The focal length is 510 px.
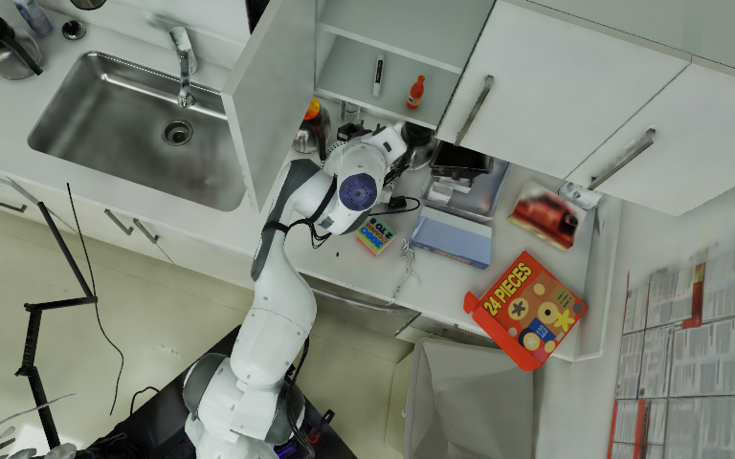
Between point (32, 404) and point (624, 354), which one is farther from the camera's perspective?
point (32, 404)

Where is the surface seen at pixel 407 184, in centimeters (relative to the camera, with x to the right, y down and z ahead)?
(13.6, -15.6, 175.6)

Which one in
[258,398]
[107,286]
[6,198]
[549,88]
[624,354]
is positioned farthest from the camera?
[107,286]

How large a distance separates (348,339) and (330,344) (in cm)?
8.8

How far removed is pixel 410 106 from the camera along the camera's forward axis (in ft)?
4.160

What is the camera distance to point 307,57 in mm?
1082

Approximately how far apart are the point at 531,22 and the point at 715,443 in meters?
0.857

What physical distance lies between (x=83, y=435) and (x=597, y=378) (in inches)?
79.49

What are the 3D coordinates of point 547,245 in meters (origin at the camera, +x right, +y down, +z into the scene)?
(0.613, 0.054, 1.737)

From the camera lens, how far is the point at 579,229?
1.710m

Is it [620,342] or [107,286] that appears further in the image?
[107,286]

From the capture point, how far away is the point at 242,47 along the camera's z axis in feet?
5.569

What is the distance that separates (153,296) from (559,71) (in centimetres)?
204.5

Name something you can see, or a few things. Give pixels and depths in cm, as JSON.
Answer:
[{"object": "red box", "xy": [511, 308], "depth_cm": 158.5}, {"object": "cabinet door", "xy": [539, 60], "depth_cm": 94.8}, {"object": "coffee carafe", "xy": [311, 135], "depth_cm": 164.2}, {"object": "blue box", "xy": [430, 233], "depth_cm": 163.6}]

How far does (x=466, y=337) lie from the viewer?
6.249 ft

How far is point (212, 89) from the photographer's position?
1.811m

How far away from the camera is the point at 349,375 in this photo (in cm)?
234.7

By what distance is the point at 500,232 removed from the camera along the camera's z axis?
5.685 ft
